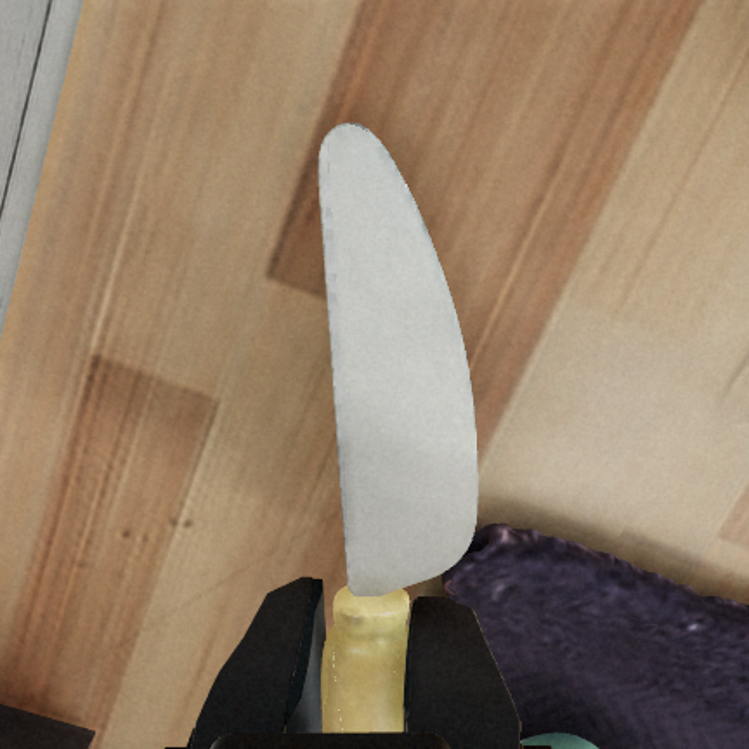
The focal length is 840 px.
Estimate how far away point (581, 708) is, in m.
0.206
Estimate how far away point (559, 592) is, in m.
0.189
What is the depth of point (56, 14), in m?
0.150
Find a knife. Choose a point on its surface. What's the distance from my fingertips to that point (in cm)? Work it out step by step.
Where the fingertips would meet: pixel (373, 637), depth ≈ 16.5 cm
Knife: pixel (363, 224), depth ≈ 13.3 cm
Ahead = object depth - fingertip depth = 13.3 - 16.5 = -3.2 cm
Right of the fingertips ≈ 0.1 cm
Down from the fingertips ≈ -7.5 cm
Straight-line distance = √(ahead² + right² + down²) = √((-3.2)² + 0.1² + (-7.5)²) = 8.2 cm
